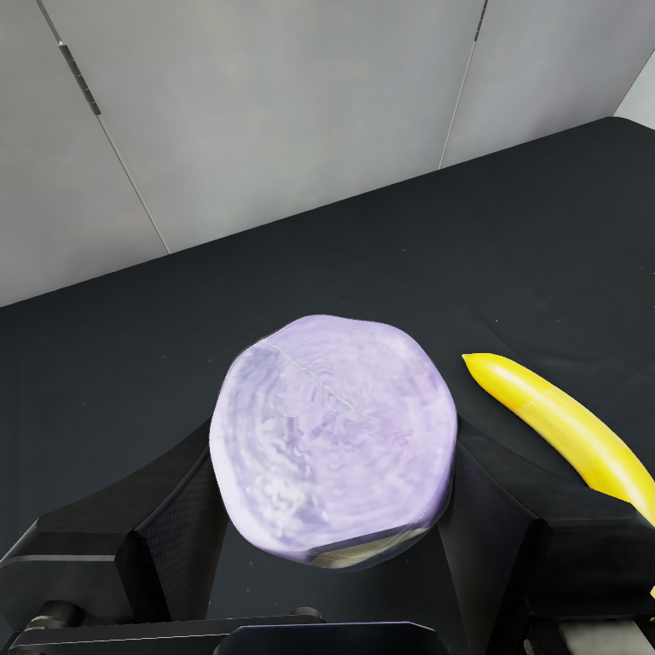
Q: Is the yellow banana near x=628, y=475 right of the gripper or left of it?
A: My answer: right.
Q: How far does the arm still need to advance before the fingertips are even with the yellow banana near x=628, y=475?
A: Something like 55 mm.
